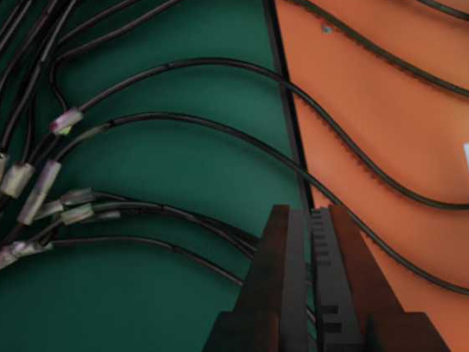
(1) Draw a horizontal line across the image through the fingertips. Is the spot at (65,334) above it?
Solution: no
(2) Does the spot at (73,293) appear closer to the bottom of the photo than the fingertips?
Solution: yes
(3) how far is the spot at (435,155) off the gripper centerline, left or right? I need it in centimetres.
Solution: 8.0 centimeters right
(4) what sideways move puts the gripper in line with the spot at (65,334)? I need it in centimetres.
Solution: 12.1 centimeters left
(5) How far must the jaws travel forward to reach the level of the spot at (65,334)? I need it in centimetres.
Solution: 9.8 centimeters
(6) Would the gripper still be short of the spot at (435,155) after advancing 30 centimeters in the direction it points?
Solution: no
